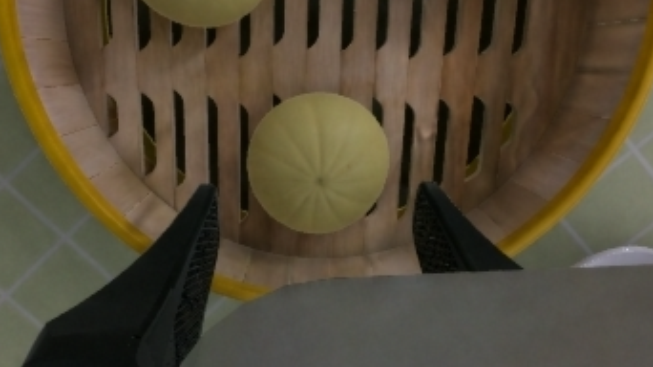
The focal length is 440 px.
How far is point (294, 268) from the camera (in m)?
0.19
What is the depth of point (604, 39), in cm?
16.8
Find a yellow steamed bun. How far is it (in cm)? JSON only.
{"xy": [319, 161], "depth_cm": 15.2}
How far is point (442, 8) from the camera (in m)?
0.18
